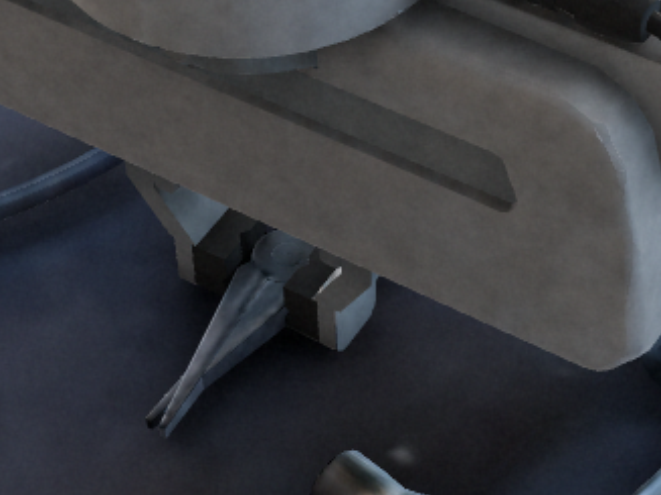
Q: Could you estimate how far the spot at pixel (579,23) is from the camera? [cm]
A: 44.1
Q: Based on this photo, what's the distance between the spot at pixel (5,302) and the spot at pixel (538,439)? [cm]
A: 13.4
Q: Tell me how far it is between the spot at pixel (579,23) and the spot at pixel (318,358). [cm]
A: 14.3
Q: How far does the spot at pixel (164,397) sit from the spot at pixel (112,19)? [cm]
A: 11.9
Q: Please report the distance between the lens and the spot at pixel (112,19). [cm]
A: 45.3
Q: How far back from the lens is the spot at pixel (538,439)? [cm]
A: 54.0
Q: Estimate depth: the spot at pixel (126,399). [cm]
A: 55.0
